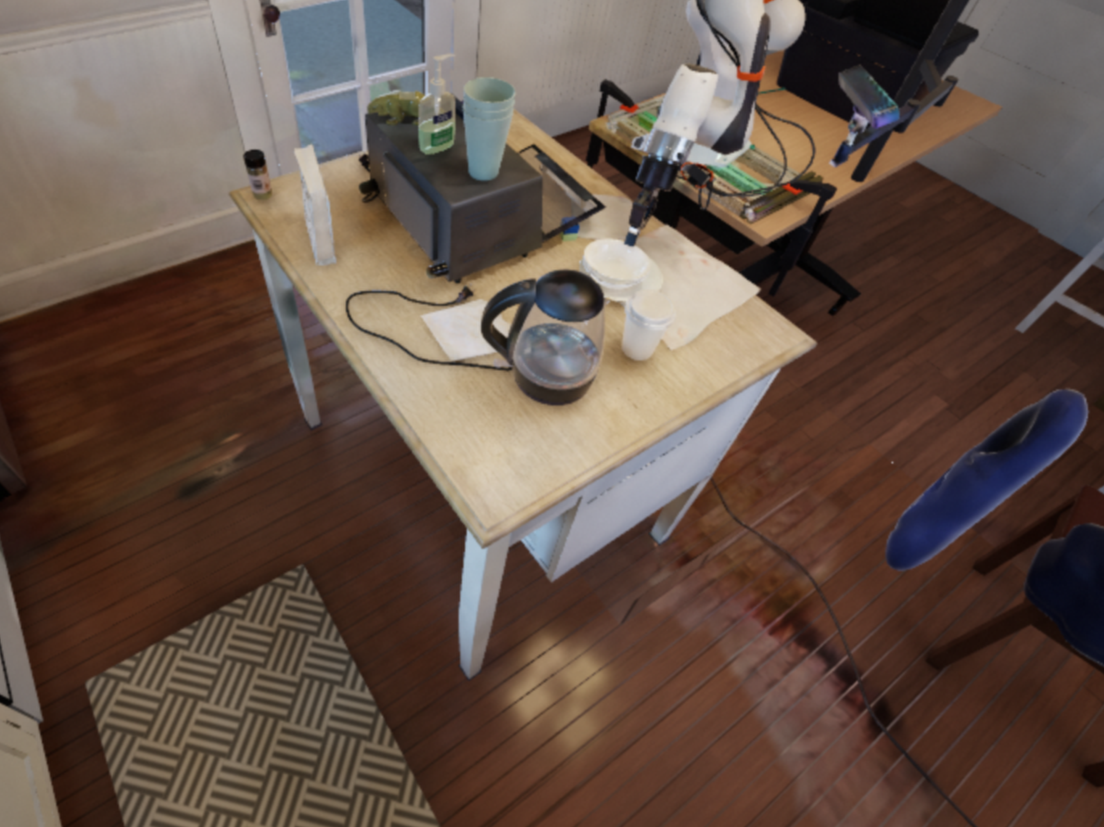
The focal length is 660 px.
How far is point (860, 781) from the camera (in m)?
1.61
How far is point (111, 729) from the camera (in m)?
1.60
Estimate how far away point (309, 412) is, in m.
2.12
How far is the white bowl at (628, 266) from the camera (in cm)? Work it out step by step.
Physical size ≈ 13.1 cm
Edges: (586, 261), (650, 261)
Apparent size = 650 - 586 = 64 px
Depth = focal length · physical size / apparent size = 660 · 13.1 / 64 = 135.1 cm
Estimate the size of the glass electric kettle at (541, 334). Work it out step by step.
Physical size ≈ 22.1 cm
Edges: (534, 397), (549, 272)
Apparent size = √((549 - 534)² + (397 - 272)²) = 126 px
